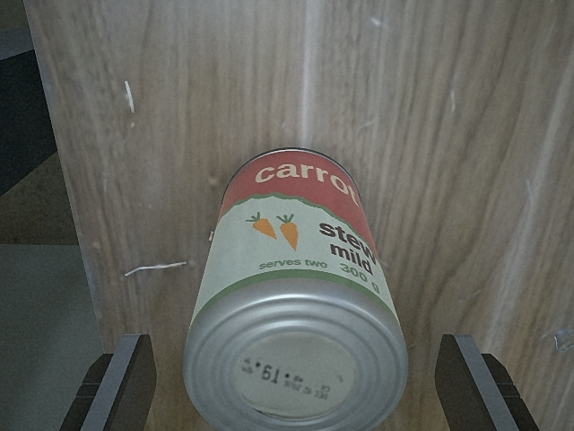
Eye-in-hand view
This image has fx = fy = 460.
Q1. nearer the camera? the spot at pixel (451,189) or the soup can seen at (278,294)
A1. Of the spot at pixel (451,189) and the soup can seen at (278,294), nearest the camera position is the soup can seen at (278,294).

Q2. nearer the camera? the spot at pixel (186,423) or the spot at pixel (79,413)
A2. Of the spot at pixel (186,423) and the spot at pixel (79,413), nearest the camera position is the spot at pixel (79,413).

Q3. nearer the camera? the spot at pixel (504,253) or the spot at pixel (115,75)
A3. Of the spot at pixel (504,253) and the spot at pixel (115,75), nearest the camera position is the spot at pixel (115,75).

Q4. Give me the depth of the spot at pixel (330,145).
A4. In this image, the depth of the spot at pixel (330,145) is roughly 8.1 in.

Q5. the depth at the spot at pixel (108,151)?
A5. Seen from the camera, the spot at pixel (108,151) lies at a depth of 8.1 in.

